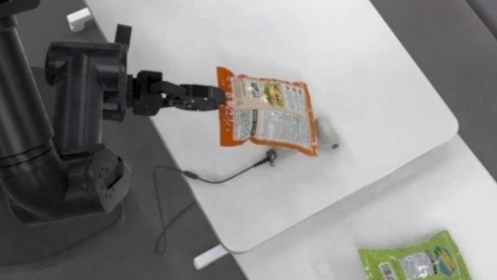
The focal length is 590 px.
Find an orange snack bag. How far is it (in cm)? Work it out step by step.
Location: (253, 110)
Edge pixels: (263, 145), (270, 78)
Span in the image = √((270 − 263)² + (145 − 78)²) = 67 px
Actual span ≈ 13.6 cm
Depth = focal length × actual span ÷ span in the image = 590 × 13.6 ÷ 67 = 119.8 cm
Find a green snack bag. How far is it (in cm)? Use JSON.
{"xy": [433, 273], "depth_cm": 115.9}
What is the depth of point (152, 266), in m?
1.909
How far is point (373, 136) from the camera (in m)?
1.293
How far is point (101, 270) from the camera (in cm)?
189.2
